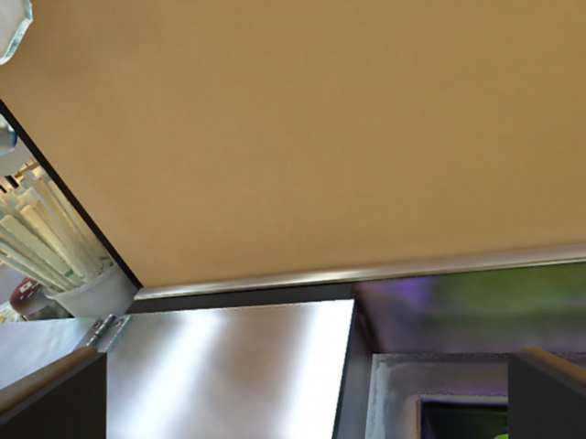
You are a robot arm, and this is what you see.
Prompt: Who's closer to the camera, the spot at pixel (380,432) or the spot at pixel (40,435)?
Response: the spot at pixel (40,435)

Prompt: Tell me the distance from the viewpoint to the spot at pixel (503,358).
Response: 29.7 cm

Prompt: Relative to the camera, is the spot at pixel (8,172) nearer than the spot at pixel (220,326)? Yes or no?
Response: no

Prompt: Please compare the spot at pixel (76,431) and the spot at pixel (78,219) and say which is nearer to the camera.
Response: the spot at pixel (76,431)

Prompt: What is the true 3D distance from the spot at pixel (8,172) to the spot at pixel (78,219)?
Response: 7.7 cm

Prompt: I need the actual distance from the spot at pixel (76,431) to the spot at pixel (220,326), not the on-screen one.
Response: 22.5 cm

